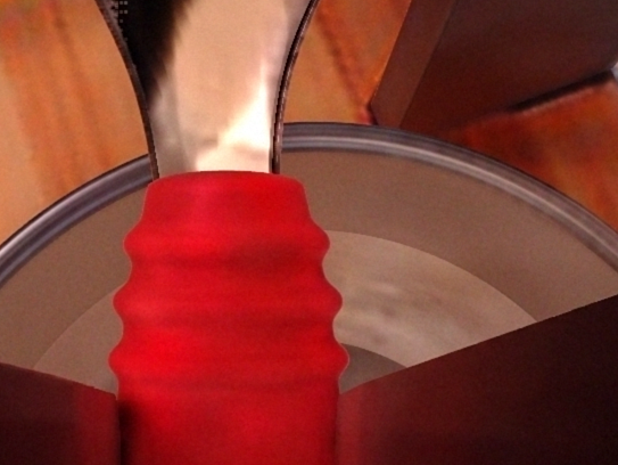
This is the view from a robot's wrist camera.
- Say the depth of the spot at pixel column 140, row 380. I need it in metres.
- The spot at pixel column 140, row 380 lies at roughly 0.077 m from the camera.
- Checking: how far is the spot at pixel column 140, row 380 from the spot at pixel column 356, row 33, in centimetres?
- The direct distance between the spot at pixel column 140, row 380 and the spot at pixel column 356, row 33 works out to 12.7 cm.
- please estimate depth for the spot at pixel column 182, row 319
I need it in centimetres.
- In this image, the depth of the spot at pixel column 182, row 319 is roughly 7.4 cm.
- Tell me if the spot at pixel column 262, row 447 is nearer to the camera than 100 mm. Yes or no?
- Yes.
